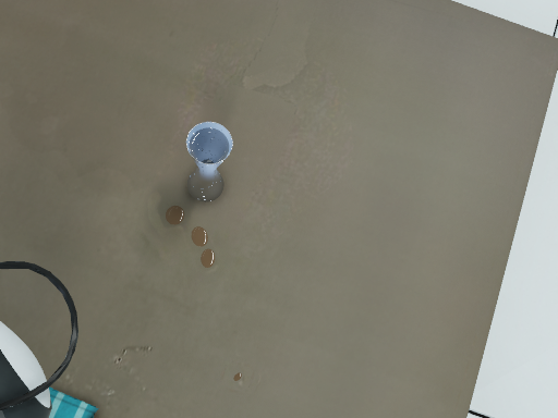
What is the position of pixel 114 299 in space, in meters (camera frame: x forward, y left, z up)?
(0.965, 0.169, -0.094)

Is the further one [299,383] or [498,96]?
[498,96]

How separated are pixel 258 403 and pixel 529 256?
34.1 centimetres

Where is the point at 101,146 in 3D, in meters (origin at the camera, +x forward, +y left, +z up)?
(1.018, 0.193, 0.068)

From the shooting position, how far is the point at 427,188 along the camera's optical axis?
1.043m

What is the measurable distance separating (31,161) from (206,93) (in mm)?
207

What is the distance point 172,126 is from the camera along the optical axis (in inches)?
40.73

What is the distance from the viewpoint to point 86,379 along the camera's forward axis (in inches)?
36.86

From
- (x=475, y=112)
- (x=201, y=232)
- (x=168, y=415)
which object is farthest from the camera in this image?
(x=475, y=112)

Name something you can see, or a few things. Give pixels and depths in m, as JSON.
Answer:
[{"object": "hourglass-shaped container", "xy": [217, 148], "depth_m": 0.916}]

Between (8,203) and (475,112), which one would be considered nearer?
(8,203)

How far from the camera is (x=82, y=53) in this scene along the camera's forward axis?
105.1 cm

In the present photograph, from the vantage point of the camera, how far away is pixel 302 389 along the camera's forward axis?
95.6 centimetres

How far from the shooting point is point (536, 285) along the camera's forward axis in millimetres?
1021

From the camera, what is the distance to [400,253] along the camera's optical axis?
101.5 cm

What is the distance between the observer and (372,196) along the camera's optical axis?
40.66 inches

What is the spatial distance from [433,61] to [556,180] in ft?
0.647

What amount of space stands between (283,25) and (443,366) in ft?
1.406
